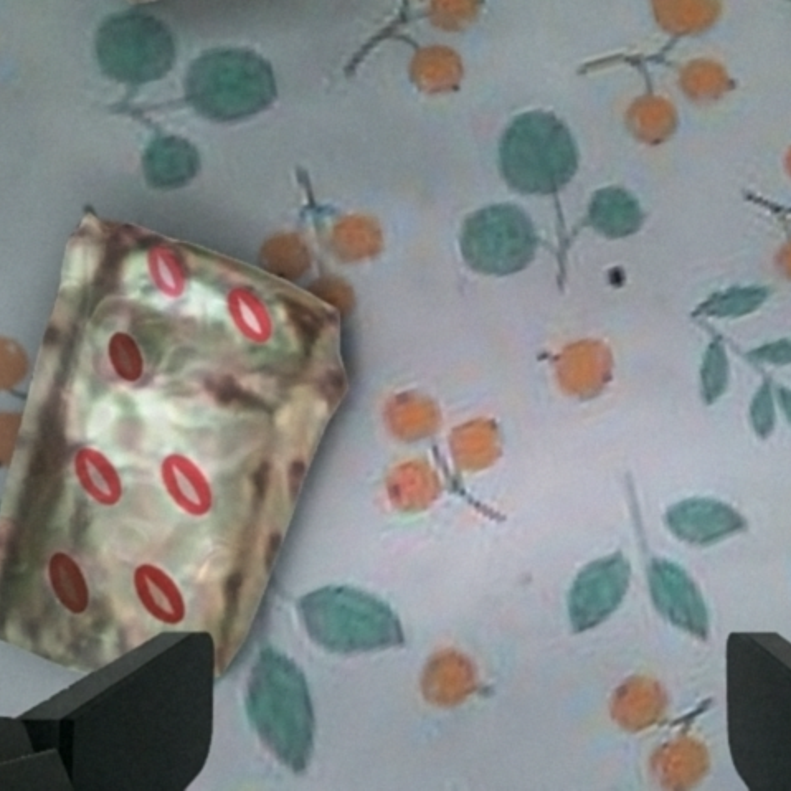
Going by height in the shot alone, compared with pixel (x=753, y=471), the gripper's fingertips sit lower.
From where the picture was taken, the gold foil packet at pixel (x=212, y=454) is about 239 millimetres away.
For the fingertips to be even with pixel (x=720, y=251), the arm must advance 160 millimetres.
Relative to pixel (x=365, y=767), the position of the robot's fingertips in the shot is higher.
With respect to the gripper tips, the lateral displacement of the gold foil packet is 97 millimetres left.
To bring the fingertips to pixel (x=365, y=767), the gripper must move 48 millimetres left, 91 millimetres down and 158 millimetres forward.
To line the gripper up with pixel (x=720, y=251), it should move 99 millimetres right and 119 millimetres up.
